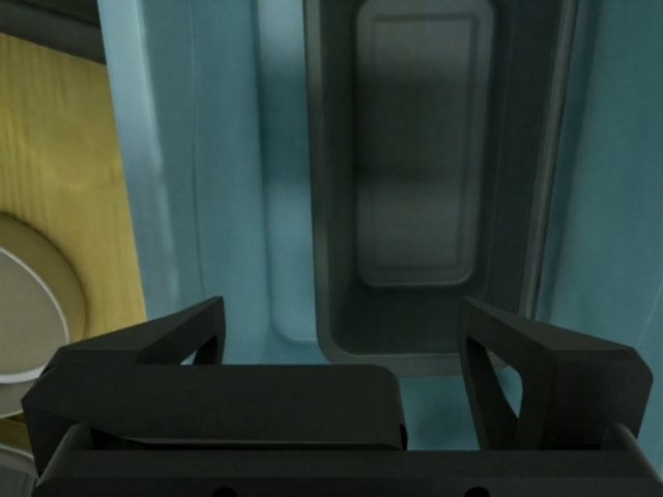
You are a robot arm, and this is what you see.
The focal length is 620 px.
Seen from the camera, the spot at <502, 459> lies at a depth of 10.0 centimetres.
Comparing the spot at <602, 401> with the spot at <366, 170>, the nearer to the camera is the spot at <602, 401>.
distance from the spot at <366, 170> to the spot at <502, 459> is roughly 30.0 centimetres
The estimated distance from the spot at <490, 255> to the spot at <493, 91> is 10.2 centimetres.
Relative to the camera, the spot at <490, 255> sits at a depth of 39.6 centimetres.
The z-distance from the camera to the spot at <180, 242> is 23.8 centimetres.
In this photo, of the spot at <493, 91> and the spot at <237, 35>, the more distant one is the spot at <493, 91>.
